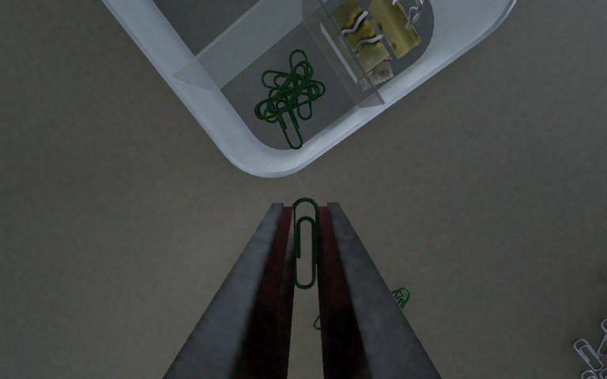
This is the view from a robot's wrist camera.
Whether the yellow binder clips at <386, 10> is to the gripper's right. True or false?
true
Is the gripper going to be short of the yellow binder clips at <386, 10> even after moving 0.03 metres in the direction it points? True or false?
true
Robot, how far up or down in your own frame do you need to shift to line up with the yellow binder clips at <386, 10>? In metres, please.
up 0.079
